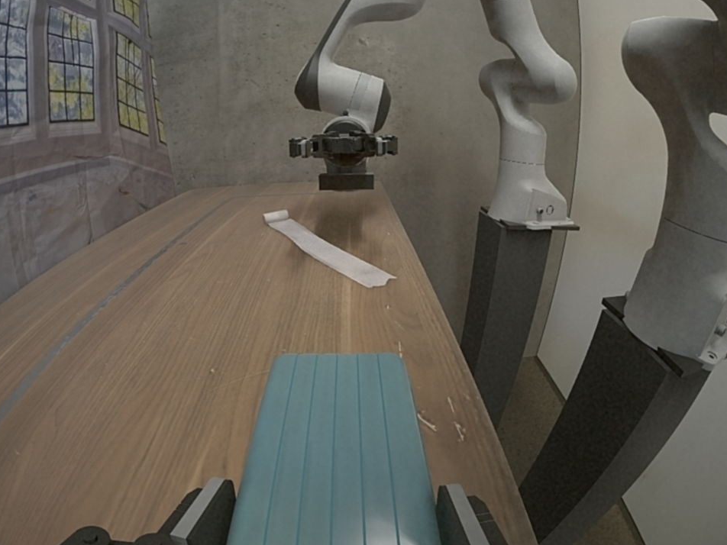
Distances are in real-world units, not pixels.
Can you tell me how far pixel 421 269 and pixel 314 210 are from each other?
0.411 metres

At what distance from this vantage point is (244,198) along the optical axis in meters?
0.977

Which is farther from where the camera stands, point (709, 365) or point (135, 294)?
point (135, 294)

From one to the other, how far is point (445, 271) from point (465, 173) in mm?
405

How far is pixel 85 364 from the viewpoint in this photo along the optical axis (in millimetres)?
277

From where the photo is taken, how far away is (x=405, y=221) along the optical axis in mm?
1293

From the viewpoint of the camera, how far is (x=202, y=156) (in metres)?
1.149

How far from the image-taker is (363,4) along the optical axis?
1.586ft

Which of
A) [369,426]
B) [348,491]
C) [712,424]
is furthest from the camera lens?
[712,424]

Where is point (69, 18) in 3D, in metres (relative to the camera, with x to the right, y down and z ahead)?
(-0.661, -0.569, 0.413)

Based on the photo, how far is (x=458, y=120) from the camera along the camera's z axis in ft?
3.739

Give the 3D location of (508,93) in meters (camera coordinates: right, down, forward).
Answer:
(0.324, -0.397, 0.648)

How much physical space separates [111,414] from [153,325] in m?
0.148

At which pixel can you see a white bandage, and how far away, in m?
[341,258], 0.539 m

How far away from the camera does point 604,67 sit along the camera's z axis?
0.866 metres

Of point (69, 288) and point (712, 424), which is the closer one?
point (69, 288)

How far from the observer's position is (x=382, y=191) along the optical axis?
1.038 metres

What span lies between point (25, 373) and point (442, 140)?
4.236 feet
